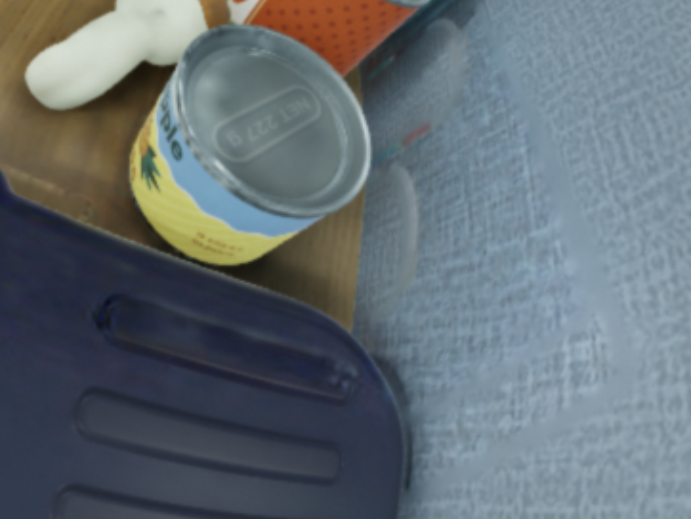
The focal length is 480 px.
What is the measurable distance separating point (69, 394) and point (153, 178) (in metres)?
0.075

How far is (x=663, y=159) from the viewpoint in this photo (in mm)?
112

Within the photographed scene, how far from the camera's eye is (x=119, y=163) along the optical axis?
0.159 metres

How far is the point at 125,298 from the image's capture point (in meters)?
0.105

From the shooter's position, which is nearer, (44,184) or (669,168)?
(669,168)

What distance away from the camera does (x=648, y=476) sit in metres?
0.090

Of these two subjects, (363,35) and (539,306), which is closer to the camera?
(539,306)

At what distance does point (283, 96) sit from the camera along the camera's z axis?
151 millimetres

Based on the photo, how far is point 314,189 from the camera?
0.147 meters

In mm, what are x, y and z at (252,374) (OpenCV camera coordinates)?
(-23, 30, 119)

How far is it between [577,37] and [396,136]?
0.351ft

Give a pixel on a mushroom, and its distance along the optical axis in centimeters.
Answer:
(102, 52), 13.5 centimeters

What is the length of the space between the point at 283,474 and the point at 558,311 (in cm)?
8.8

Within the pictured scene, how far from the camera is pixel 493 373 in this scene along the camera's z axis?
14.1 cm

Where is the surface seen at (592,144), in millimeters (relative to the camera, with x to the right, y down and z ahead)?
(79, -35, 135)

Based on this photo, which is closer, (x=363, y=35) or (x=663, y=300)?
(x=663, y=300)

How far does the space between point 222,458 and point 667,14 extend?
7.29 inches

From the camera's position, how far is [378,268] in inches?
8.30
